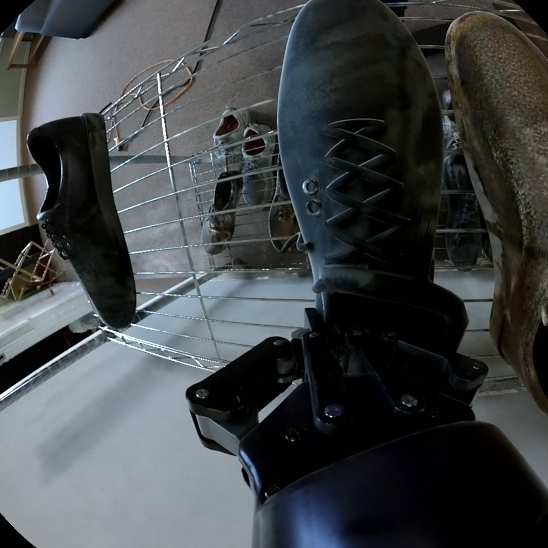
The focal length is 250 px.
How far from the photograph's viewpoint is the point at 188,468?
220 millimetres

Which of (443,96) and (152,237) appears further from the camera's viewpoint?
(152,237)

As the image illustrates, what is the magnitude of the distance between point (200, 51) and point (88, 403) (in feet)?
1.852

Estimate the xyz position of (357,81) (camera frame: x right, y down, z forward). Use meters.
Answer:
(0.038, -0.087, 0.086)

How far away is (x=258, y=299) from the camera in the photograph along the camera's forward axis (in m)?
0.247

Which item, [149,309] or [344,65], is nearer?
[344,65]

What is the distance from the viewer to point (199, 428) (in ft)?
0.285

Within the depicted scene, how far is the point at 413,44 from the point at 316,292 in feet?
0.483

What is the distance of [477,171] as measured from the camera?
119mm

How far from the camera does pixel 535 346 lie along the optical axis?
117mm

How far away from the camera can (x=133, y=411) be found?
1.045 feet

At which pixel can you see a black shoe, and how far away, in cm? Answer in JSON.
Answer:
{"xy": [85, 167], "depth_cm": 23.6}

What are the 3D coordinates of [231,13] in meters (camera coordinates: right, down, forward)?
(-0.166, -1.014, 0.586)

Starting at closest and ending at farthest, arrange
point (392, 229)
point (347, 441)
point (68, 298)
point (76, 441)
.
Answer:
point (347, 441) → point (392, 229) → point (76, 441) → point (68, 298)

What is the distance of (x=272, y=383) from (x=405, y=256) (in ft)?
0.286

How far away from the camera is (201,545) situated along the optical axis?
0.413 ft

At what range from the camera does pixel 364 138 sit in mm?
81

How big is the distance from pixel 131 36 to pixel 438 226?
1718 mm
